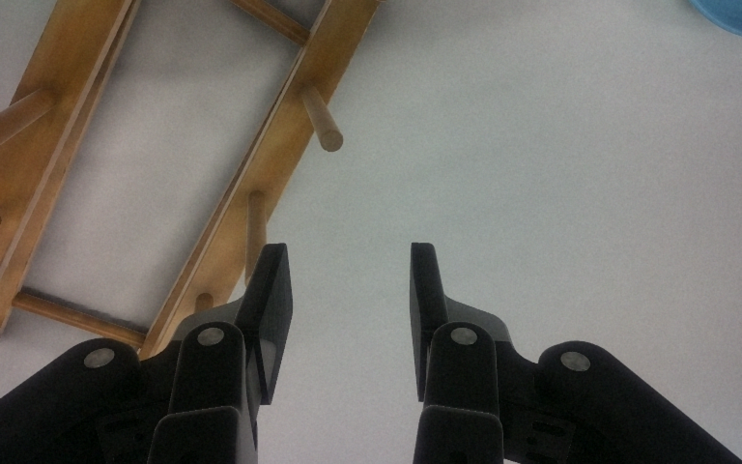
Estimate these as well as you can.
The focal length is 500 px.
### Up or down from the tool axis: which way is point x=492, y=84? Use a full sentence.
In gripper coordinates, pointing straight at point x=492, y=84 requires the gripper to move up.

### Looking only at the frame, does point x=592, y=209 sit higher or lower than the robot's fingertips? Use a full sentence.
Point x=592, y=209 is higher in the frame.

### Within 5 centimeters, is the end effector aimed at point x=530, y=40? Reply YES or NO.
NO.

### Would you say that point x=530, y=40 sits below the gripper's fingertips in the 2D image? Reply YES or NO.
NO.

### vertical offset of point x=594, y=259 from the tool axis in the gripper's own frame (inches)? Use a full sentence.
The up/down move of the end effector in its own frame that lines it up with point x=594, y=259 is 4.5 inches down.

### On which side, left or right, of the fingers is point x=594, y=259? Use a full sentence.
Relative to my fingers, point x=594, y=259 is on my right.

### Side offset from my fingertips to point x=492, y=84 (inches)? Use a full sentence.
Seen from the wrist camera, point x=492, y=84 is offset from the fingertips by 3.1 inches to the right.

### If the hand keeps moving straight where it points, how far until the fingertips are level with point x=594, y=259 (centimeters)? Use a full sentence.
The forward distance from the fingertips along the gripper's axis to point x=594, y=259 is 19.8 centimeters.

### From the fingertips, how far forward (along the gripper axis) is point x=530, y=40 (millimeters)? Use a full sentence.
Measured along the approach axis, the fingertips are short of point x=530, y=40 by 187 millimeters.

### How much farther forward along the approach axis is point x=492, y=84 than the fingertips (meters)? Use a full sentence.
Along the tool axis, point x=492, y=84 sits beyond the tool tip by 0.183 meters.

